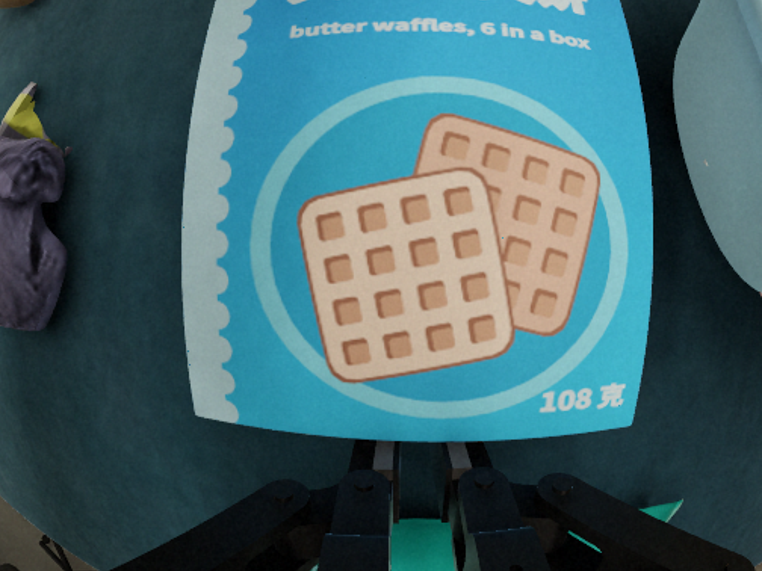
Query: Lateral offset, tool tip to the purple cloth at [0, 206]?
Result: Estimate: 22 cm left.
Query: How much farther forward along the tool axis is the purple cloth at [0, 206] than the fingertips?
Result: Still 1 cm.
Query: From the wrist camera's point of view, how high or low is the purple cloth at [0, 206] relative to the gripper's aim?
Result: About 9 cm up.
